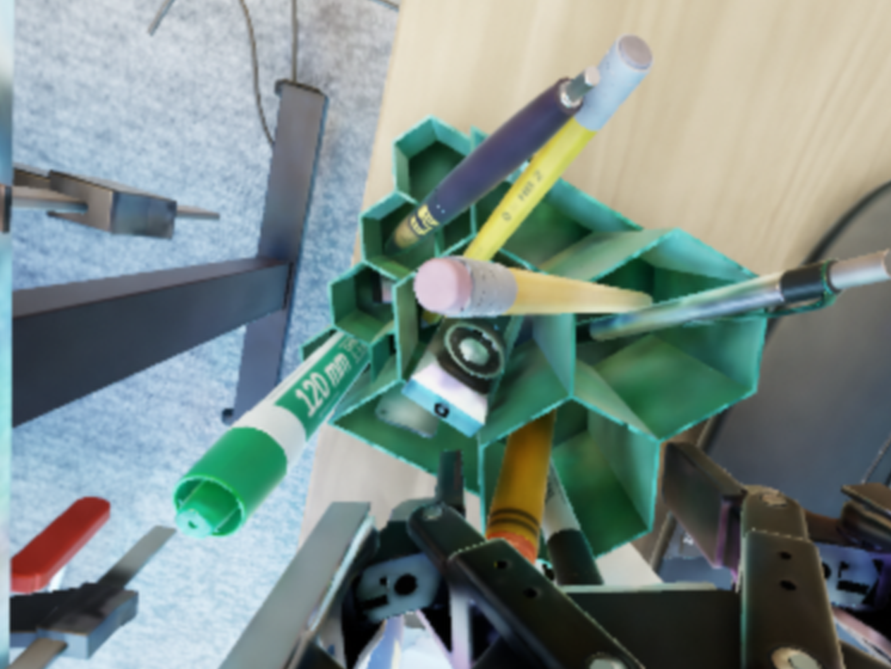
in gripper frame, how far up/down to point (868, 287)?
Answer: 5.3 cm up.
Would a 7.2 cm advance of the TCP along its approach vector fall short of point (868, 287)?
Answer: No.
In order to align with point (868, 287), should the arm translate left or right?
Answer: Right.
